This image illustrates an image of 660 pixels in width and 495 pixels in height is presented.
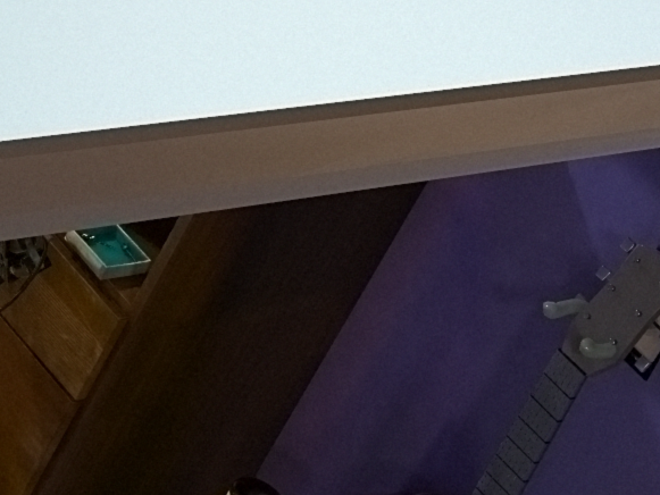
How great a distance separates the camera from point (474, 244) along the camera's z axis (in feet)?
14.84

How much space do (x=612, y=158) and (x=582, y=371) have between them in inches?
10.93

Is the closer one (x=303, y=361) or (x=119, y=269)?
(x=119, y=269)

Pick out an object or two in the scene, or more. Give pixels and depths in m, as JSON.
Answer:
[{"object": "teal box", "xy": [117, 265], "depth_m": 4.366}]

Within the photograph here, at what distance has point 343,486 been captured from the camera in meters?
4.71

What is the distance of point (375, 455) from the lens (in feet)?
15.30

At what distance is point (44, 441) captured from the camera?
4439mm

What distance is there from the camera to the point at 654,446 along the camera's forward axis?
14.354 ft

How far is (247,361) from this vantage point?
15.006 ft

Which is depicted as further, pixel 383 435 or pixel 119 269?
pixel 383 435

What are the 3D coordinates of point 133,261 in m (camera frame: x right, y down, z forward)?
(-0.222, 0.016, 4.416)

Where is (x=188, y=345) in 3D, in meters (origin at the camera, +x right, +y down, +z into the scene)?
(-0.162, 0.112, 4.459)

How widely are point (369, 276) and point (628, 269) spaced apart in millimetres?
478

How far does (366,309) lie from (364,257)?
94 millimetres

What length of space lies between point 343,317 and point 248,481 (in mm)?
382

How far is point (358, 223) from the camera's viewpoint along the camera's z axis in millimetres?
4514

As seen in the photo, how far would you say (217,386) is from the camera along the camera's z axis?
4.57 m
